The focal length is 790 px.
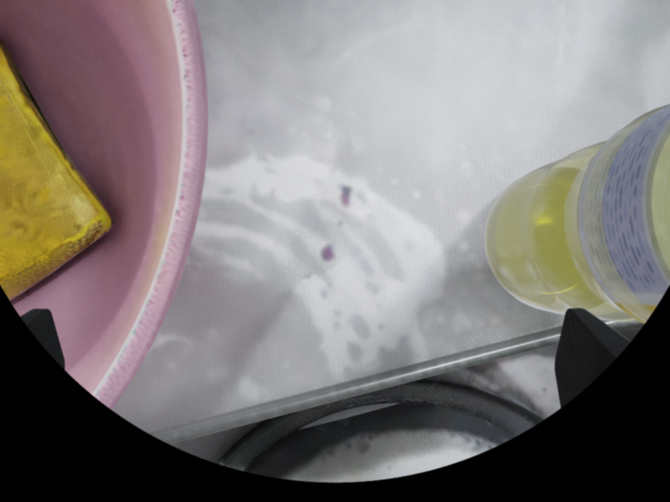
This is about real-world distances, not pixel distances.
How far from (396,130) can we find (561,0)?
100 mm

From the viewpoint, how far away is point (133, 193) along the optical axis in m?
0.343

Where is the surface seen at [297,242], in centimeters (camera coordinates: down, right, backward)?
(-0.4, -1.7, -35.6)

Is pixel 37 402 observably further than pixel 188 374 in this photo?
No

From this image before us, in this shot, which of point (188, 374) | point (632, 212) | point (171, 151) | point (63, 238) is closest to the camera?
point (632, 212)

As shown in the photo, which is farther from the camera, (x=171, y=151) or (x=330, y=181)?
(x=330, y=181)

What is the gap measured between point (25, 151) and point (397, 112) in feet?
0.528

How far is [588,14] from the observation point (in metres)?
0.369

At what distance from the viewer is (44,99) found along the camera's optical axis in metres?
0.351

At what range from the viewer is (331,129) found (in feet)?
1.179

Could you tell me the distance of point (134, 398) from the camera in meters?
0.348

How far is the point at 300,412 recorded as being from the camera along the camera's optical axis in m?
0.464

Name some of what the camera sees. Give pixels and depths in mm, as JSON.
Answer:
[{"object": "steel sink", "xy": [313, 399], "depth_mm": 353}]

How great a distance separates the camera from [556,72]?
36.7 centimetres

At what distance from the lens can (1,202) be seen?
0.320 m

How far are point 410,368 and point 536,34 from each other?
16.5cm

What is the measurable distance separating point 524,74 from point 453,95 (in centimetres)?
3.5

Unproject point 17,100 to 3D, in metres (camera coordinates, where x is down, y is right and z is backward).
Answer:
(-0.061, -0.130, -0.324)
